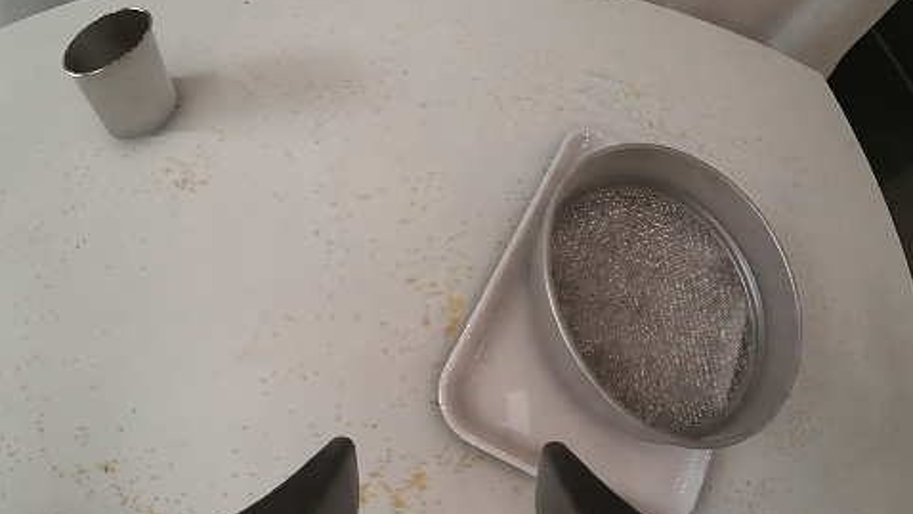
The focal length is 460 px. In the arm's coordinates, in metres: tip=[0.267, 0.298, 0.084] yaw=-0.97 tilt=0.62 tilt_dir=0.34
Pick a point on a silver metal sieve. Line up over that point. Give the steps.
Silver metal sieve: at (778, 342)
Spot straight below the gripper: (401, 460)
Offset right in the image ~ 0.265 m
Offset up in the image ~ 0.075 m
Image right, in the arm's axes = (cos(yaw), sin(yaw)) = (cos(-0.97), sin(-0.97)) = (0.565, -0.825)
Image up, in the arm's axes = (-sin(yaw), cos(yaw)) = (0.825, 0.565)
Move = offset right * image right + offset up * image up = 0.265 * (0.565, -0.825) + 0.075 * (0.825, 0.565) = (0.212, -0.176) m
New position = tip + move = (0.267, 0.298) + (0.212, -0.176) = (0.479, 0.122) m
Distance to move = sqrt(0.212**2 + (-0.176)**2) = 0.276 m
Lined up before moving (within 0.02 m)? 0.276 >= 0.02, so no
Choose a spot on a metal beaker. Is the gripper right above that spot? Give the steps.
Metal beaker: at (138, 96)
Spot straight below the gripper: (401, 460)
Offset right in the image ~ -0.202 m
Offset up in the image ~ 0.215 m
Image right, in the arm's axes = (cos(yaw), sin(yaw)) = (cos(-0.97), sin(-0.97)) = (0.565, -0.825)
Image up, in the arm's axes = (-sin(yaw), cos(yaw)) = (0.825, 0.565)
Move = offset right * image right + offset up * image up = -0.202 * (0.565, -0.825) + 0.215 * (0.825, 0.565) = (0.063, 0.288) m
New position = tip + move = (0.267, 0.298) + (0.063, 0.288) = (0.330, 0.586) m
Distance to move = sqrt(0.063**2 + 0.288**2) = 0.295 m
Lined up (within 0.02 m)? 0.295 >= 0.02, so no
